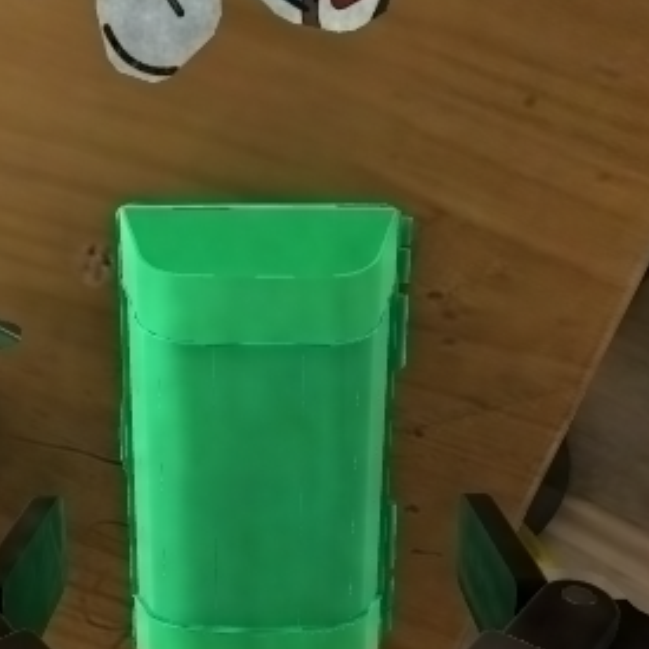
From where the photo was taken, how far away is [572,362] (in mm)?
290

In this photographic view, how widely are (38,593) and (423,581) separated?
7.85 inches

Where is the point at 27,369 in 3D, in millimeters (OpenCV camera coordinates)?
(-113, 17, 272)

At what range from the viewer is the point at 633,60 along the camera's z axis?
0.879 ft

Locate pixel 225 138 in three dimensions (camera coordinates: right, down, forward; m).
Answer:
(-0.036, -0.066, 0.261)

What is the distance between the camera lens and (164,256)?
0.587 feet

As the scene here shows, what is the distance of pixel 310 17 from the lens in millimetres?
255

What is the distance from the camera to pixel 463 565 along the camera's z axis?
15.9 cm

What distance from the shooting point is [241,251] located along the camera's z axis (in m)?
0.181

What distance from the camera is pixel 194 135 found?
10.23 inches

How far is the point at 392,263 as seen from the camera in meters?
0.202

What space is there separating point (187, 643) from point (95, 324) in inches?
4.93

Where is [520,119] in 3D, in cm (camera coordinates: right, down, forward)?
(6.7, -7.2, 26.9)

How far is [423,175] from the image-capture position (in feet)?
0.886
